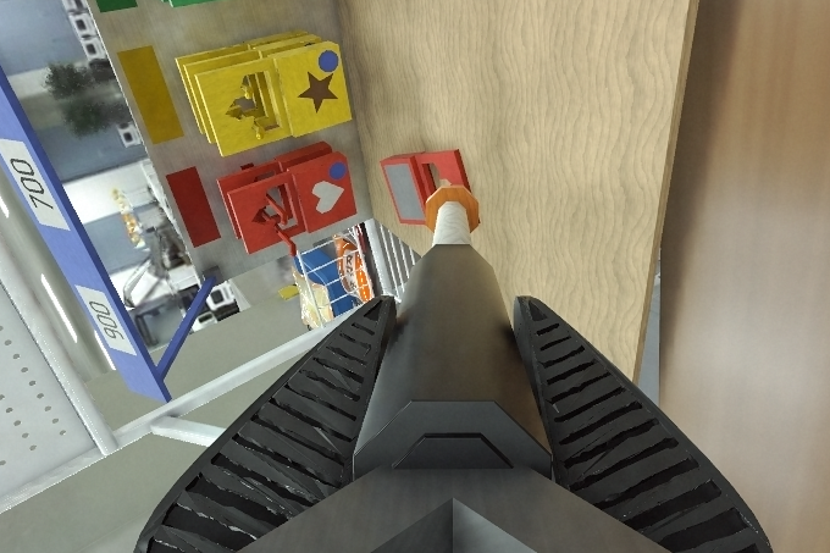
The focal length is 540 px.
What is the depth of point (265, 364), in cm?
64.6
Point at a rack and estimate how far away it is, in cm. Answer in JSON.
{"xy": [53, 453], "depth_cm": 54.2}
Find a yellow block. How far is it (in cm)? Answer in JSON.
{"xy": [314, 77], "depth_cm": 42.7}
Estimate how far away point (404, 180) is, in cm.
48.6
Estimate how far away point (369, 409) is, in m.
0.075
